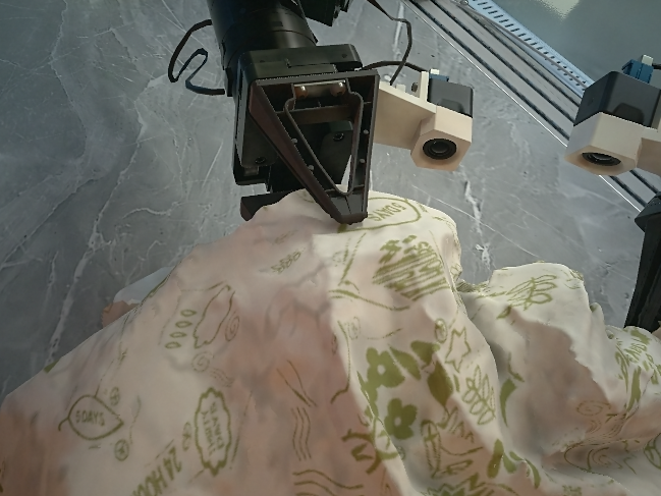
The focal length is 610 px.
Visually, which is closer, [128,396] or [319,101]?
[128,396]

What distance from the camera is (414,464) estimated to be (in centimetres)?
25.3

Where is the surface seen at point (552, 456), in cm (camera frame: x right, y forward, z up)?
(10.3, 28.5, -9.7)

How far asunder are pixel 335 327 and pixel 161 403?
9.1 cm

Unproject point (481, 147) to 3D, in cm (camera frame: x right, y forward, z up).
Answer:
(16.2, 66.2, 10.8)

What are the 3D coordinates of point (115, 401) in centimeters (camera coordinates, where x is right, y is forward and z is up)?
(-10.0, 28.0, -7.1)

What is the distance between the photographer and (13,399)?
32.0cm

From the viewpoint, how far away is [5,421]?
0.32 meters

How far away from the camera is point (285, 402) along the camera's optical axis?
10.40 inches

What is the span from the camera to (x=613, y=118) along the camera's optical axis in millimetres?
326

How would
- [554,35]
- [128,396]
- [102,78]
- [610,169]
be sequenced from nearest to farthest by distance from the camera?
[128,396] → [610,169] → [102,78] → [554,35]

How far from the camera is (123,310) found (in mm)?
345

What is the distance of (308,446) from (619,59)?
2.538 feet

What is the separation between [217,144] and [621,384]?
0.44m

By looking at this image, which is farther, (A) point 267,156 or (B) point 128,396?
(A) point 267,156

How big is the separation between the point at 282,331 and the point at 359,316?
0.03m

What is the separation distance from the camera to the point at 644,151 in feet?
1.11

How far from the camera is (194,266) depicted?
0.996ft

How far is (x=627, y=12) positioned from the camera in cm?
91.5

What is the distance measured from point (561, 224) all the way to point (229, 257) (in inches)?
16.43

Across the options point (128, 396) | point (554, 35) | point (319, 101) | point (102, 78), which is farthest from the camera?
point (554, 35)

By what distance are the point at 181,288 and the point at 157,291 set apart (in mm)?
15

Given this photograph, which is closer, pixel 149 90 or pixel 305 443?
pixel 305 443
